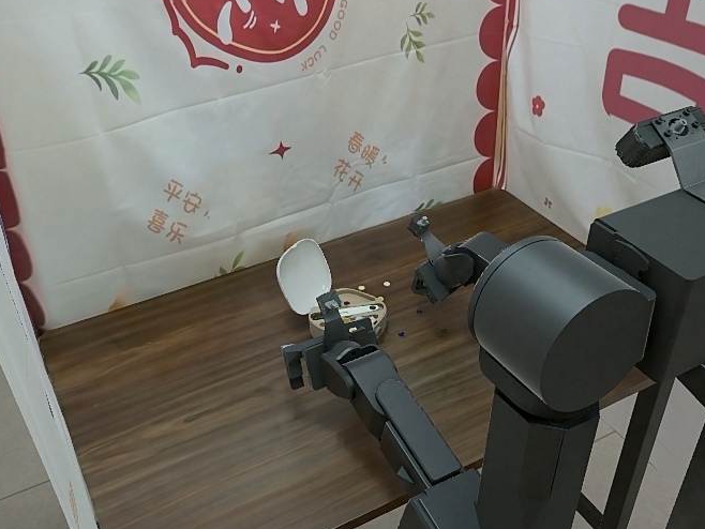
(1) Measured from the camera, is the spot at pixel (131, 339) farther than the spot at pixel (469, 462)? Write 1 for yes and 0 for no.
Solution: 1
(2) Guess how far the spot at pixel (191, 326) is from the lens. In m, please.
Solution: 1.33
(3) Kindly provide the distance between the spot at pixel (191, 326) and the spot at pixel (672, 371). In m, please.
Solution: 0.87
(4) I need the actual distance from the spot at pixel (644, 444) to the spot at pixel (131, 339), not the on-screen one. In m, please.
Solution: 0.96
